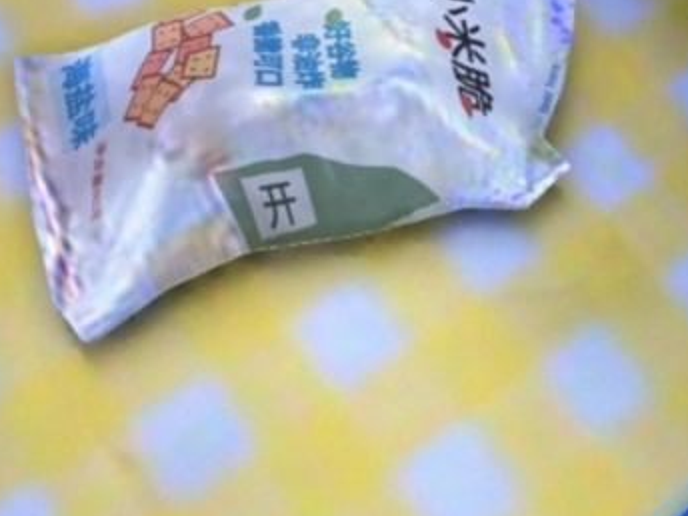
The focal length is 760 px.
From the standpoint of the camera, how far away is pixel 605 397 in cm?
22.3

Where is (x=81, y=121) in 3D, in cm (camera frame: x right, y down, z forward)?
(-8.0, -4.2, 24.3)

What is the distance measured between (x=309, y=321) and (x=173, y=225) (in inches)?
1.95

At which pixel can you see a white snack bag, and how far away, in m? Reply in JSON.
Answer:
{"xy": [113, 175], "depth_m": 0.228}

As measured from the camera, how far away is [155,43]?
0.236 metres

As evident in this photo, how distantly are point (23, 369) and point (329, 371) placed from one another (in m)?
0.087

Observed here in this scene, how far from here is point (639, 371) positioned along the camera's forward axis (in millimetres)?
226

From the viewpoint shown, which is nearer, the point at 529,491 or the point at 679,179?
the point at 529,491

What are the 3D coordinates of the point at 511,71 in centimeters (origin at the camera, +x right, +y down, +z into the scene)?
(5.7, -6.4, 25.1)

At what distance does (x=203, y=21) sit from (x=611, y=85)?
0.473 ft

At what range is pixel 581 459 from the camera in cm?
21.7

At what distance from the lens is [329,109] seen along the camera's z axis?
0.219m

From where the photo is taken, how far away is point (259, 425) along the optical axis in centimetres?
22.3

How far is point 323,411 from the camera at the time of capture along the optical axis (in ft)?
0.734

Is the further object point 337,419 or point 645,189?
point 645,189

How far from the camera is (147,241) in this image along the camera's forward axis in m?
0.218

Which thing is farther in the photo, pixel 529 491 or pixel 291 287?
pixel 291 287
